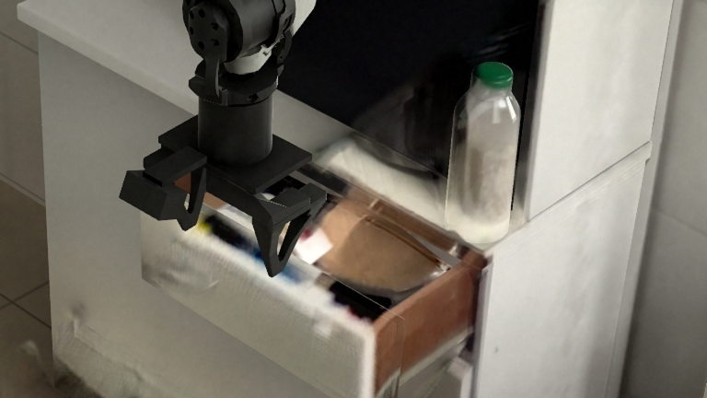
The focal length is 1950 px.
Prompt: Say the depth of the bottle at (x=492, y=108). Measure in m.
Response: The depth is 2.18 meters.

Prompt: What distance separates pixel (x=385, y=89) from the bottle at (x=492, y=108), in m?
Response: My estimate is 0.22 meters.

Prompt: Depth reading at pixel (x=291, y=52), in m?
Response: 2.46 meters or so.

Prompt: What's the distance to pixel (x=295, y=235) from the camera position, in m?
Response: Its depth is about 1.53 meters.

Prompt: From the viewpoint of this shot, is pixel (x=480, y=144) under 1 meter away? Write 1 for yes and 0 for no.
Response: 0

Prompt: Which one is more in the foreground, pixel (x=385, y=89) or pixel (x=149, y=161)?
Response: Should be pixel (x=149, y=161).

